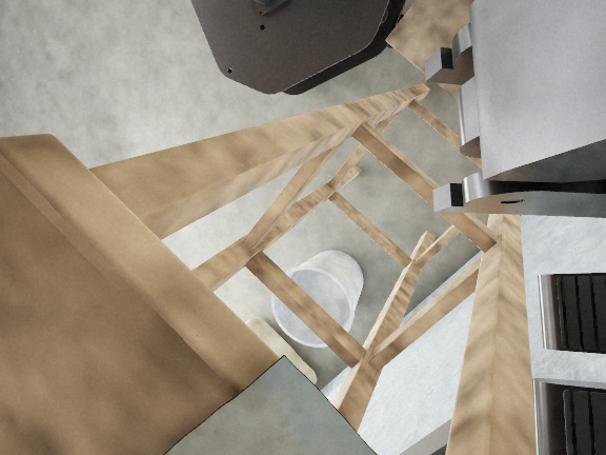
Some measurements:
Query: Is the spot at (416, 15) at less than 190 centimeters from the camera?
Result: yes
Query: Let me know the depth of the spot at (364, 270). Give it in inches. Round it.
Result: 66 inches
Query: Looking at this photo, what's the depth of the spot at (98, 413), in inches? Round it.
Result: 6 inches
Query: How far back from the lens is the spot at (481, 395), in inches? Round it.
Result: 11 inches
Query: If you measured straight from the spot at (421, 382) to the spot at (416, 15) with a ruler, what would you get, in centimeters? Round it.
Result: 84 centimeters
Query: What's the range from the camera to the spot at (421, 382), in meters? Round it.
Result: 1.04 meters
